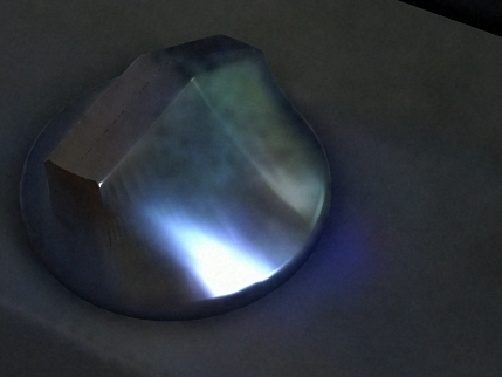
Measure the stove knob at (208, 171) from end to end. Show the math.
Actual size: about 4.4 cm
Edges: (50, 273), (300, 113)
Apparent size = sqrt((300 - 50)^2 + (273 - 113)^2) = 297 px
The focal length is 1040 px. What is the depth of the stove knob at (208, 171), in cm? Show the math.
Distance from the camera = focal length * actual size / apparent size = 1040 * 4.4 / 297 = 15.4 cm
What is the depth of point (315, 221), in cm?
15.6
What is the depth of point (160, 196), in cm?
13.8
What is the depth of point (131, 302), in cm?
14.4
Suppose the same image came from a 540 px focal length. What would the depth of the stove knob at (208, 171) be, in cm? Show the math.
Distance from the camera = focal length * actual size / apparent size = 540 * 4.4 / 297 = 8.0 cm
